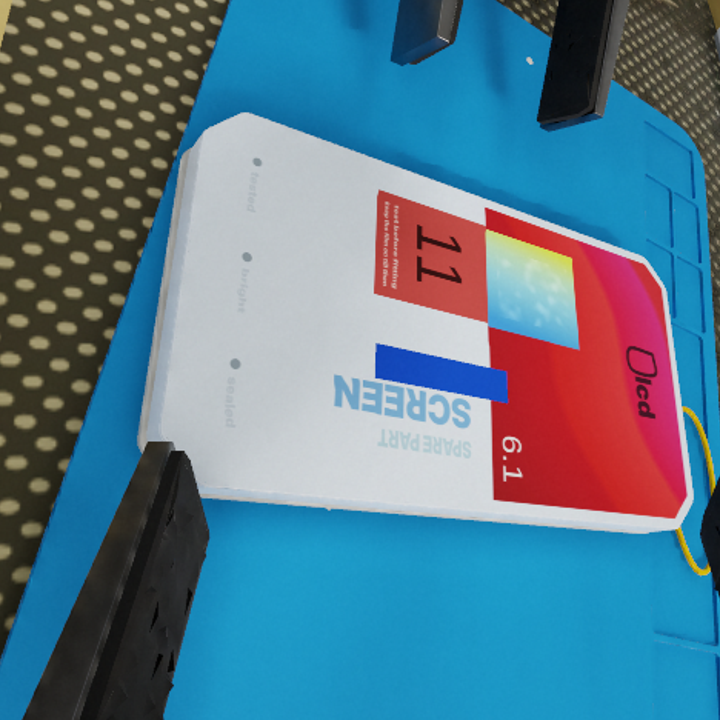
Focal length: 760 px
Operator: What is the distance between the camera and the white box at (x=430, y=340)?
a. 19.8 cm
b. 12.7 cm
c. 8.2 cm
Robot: a.
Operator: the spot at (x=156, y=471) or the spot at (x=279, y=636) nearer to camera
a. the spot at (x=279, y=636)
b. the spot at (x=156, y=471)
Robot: b.
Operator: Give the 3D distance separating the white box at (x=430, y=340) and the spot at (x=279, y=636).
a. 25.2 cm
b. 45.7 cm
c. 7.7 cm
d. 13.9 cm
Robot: c.
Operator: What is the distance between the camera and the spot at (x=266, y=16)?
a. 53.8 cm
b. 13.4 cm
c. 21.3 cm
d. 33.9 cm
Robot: c.
